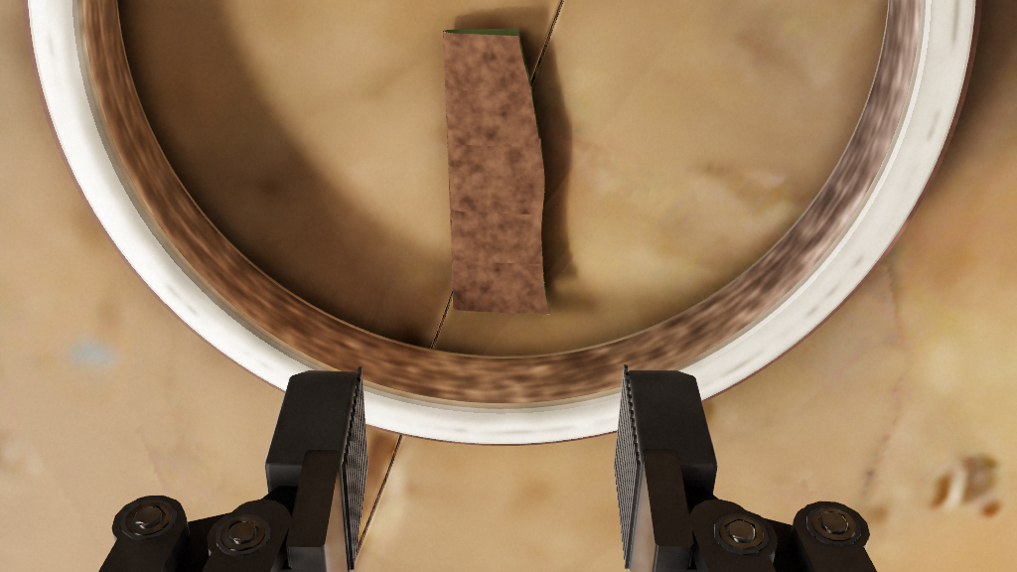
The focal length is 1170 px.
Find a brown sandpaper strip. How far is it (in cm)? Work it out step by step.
Position in the image: (494, 227)
Endpoints: (491, 28), (501, 312)
Size in the image = √((501 - 491)² + (312 - 28)²) = 284 px
Physical size ≈ 5.8 cm
Distance = focal length × physical size / size in the image = 1170 × 5.8 / 284 = 23.9 cm
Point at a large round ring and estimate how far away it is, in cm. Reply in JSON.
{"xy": [430, 387], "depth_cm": 23.6}
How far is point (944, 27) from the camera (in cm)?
19.7
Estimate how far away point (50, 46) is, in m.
0.199
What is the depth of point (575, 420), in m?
0.233
